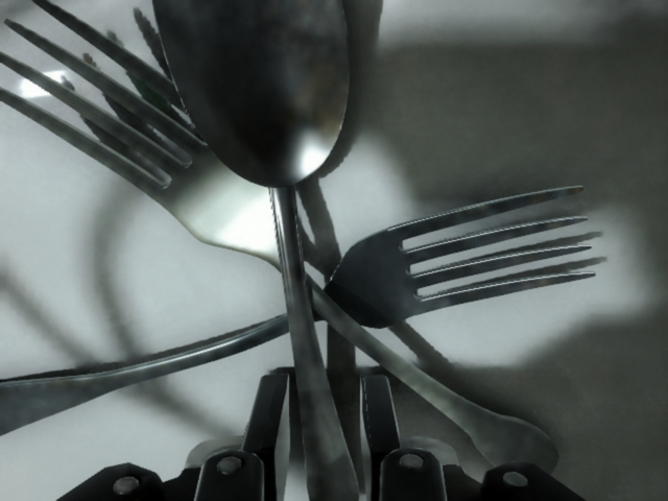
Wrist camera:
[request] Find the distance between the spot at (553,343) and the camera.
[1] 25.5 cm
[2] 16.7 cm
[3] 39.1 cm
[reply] [2]
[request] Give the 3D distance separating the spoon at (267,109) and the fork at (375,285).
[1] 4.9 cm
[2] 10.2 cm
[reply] [1]
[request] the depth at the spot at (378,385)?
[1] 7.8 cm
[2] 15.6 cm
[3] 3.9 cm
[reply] [2]
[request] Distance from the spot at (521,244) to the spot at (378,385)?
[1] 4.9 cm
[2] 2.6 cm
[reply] [1]
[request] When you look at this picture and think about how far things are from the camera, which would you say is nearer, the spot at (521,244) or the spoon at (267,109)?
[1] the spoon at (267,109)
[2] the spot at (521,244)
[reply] [1]
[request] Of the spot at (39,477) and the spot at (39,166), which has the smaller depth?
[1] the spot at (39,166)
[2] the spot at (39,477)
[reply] [1]
